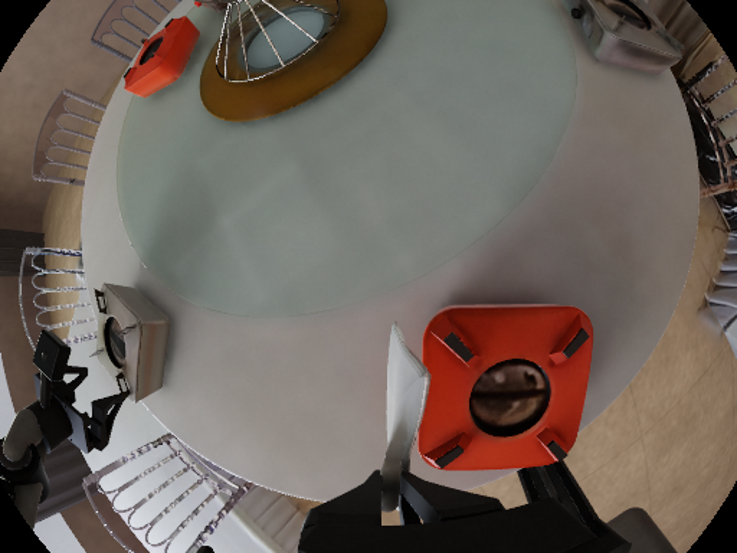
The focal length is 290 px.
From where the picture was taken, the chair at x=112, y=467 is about 454 mm away.
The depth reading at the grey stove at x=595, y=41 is 236 mm.
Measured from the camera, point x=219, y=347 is 392 mm away.
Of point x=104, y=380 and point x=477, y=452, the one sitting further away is point x=104, y=380.
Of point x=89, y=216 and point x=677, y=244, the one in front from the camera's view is point x=677, y=244.
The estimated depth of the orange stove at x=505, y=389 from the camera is 244 mm.
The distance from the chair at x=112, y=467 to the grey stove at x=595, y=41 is 1396 mm.
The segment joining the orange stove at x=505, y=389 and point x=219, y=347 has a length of 388 mm.
